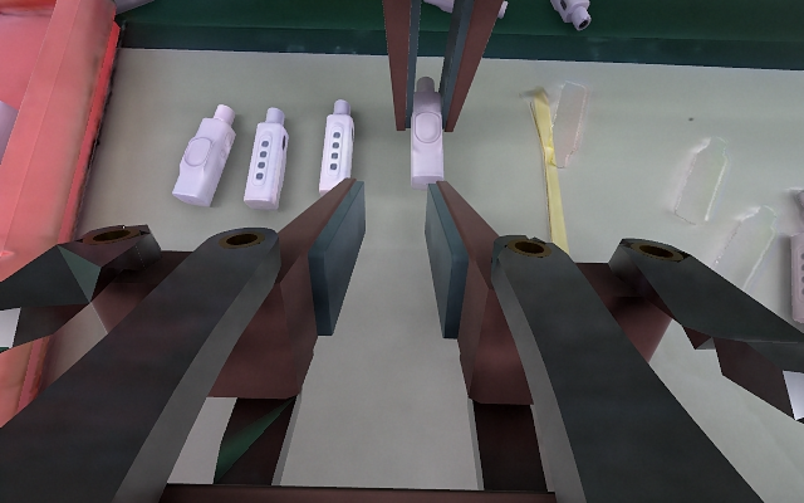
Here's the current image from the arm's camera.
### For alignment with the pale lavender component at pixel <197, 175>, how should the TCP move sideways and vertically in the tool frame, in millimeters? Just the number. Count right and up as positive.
[-99, +4]

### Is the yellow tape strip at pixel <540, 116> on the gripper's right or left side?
right

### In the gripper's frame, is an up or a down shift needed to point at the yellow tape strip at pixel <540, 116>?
up

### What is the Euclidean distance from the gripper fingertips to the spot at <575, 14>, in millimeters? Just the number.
205

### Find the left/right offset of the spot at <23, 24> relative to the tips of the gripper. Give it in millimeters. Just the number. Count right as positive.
-218

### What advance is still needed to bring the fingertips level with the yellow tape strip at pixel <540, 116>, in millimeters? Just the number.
88

